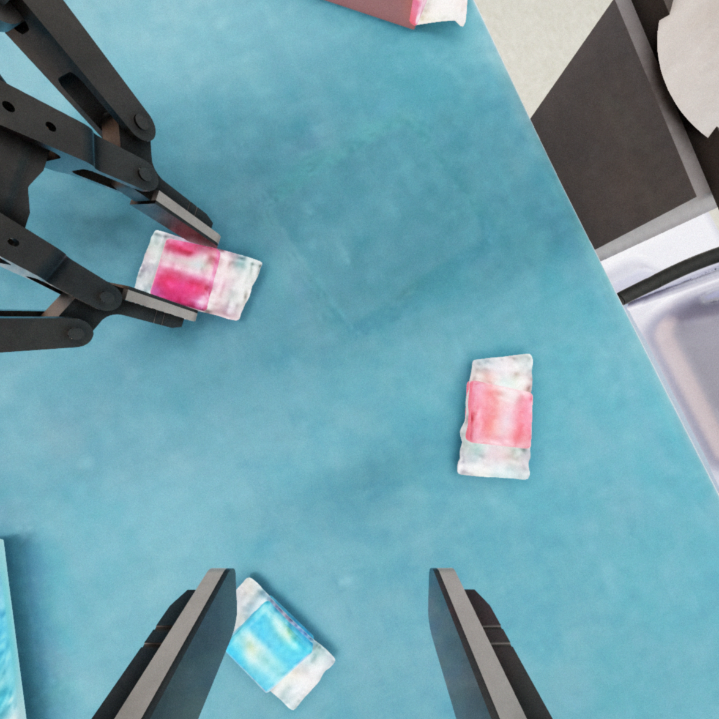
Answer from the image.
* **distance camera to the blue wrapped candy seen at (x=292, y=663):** 139 millimetres
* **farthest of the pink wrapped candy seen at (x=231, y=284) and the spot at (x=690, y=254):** the spot at (x=690, y=254)
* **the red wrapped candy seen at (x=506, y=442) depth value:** 155 millimetres
